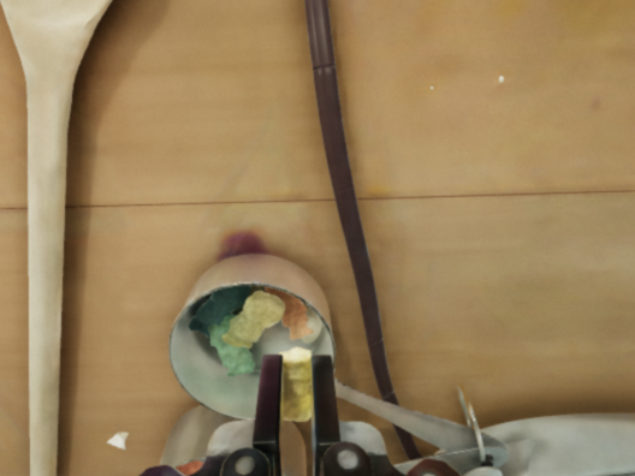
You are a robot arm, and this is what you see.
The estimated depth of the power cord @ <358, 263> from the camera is 16 centimetres.
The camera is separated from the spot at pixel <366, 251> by 15 centimetres.
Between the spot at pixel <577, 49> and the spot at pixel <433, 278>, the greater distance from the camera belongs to the spot at pixel <433, 278>.
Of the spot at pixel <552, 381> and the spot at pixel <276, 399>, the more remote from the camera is the spot at pixel <552, 381>.
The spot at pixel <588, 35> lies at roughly 15 centimetres from the camera.
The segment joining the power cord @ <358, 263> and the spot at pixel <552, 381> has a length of 13 centimetres.
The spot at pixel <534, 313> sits 20 centimetres from the camera.
